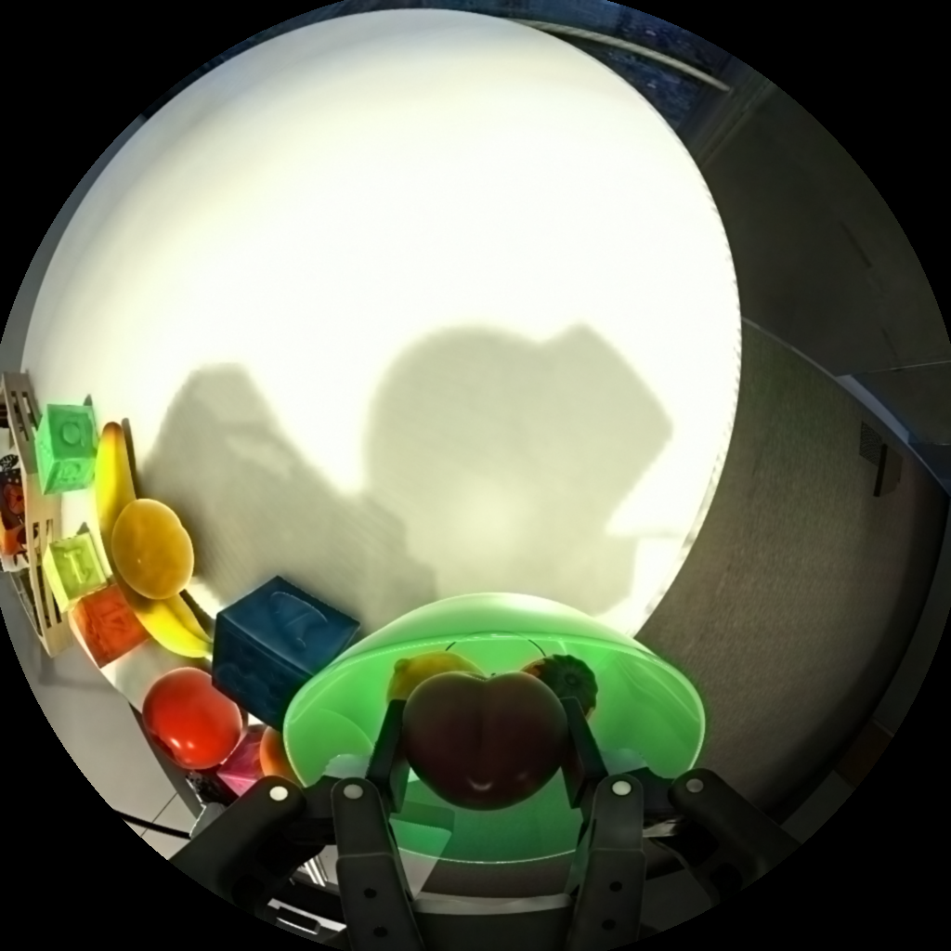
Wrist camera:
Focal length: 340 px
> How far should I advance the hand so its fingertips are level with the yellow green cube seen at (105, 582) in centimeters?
6.3
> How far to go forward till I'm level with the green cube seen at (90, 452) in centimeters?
5.4
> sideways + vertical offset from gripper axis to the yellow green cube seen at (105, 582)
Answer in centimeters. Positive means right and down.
[-34.0, +1.9]
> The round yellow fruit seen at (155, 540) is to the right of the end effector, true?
No
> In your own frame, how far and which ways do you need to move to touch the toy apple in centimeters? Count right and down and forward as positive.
[-19.7, +6.2, +1.7]
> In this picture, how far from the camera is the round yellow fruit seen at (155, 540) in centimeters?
12.0
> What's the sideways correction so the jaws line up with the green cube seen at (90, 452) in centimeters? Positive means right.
-31.5
